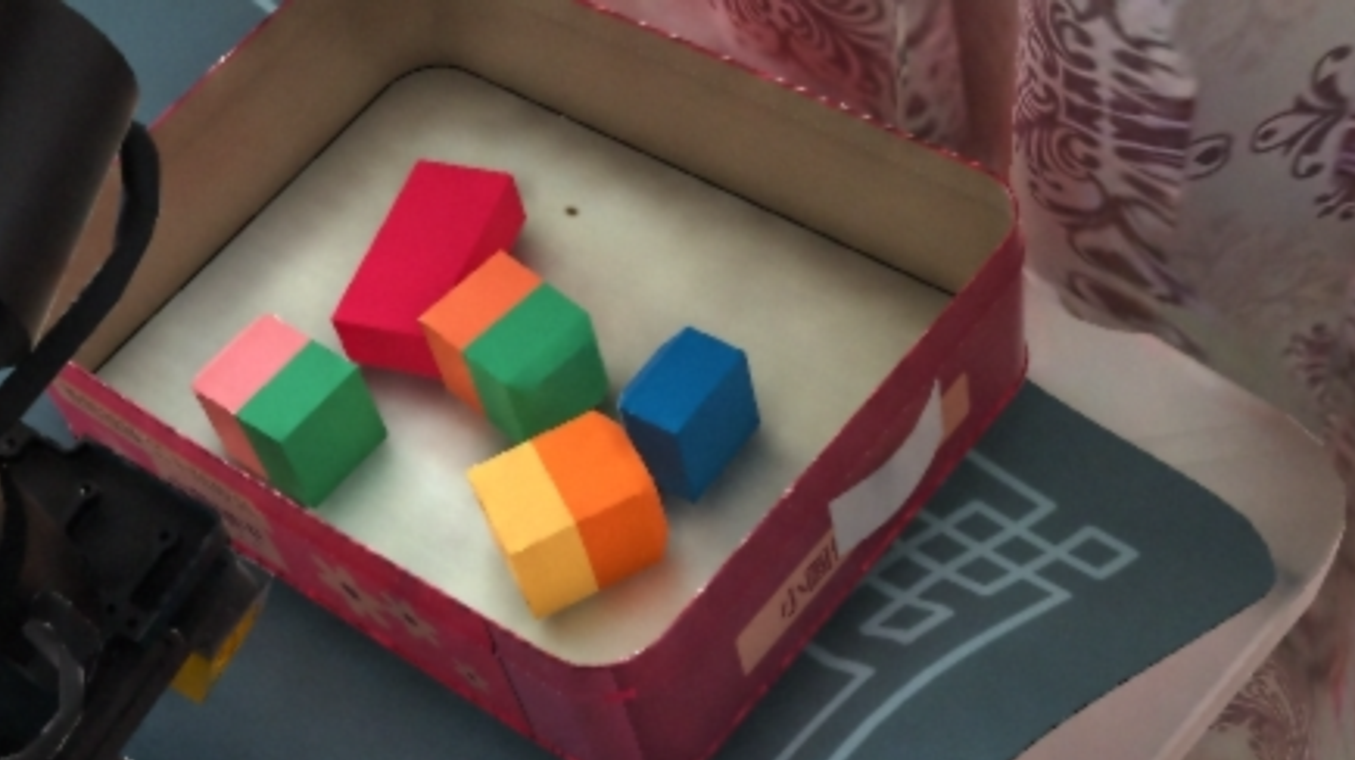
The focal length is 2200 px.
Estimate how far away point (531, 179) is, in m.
0.695
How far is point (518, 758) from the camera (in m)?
0.596
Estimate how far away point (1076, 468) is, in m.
0.624
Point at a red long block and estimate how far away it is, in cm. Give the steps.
Location: (384, 306)
Opposite edges: (376, 365), (482, 168)
Span in pixels = sqrt((482 - 376)^2 + (365 - 168)^2) = 224 px
Real span ≈ 6.9 cm
Depth = focal length * real span / span in pixels = 2200 * 6.9 / 224 = 67.8 cm
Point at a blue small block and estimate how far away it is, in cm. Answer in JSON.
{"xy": [689, 397], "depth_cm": 59.3}
